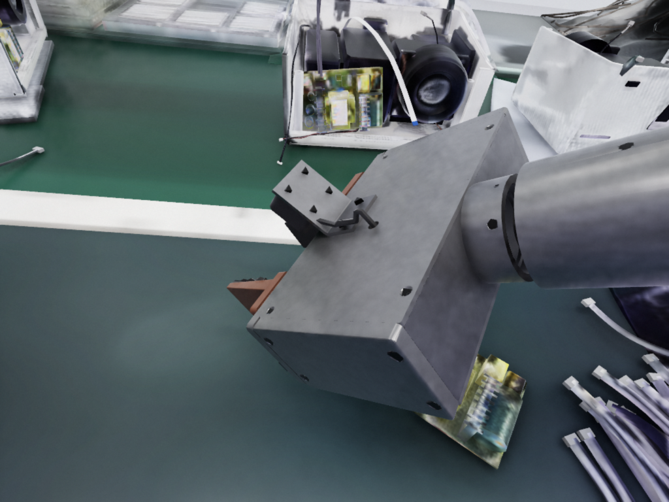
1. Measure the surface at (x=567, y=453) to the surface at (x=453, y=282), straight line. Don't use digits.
Two hundred four millimetres
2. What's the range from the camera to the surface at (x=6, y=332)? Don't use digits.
Two hundred seventy-seven millimetres
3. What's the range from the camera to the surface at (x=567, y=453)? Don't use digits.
Two hundred fifty-four millimetres
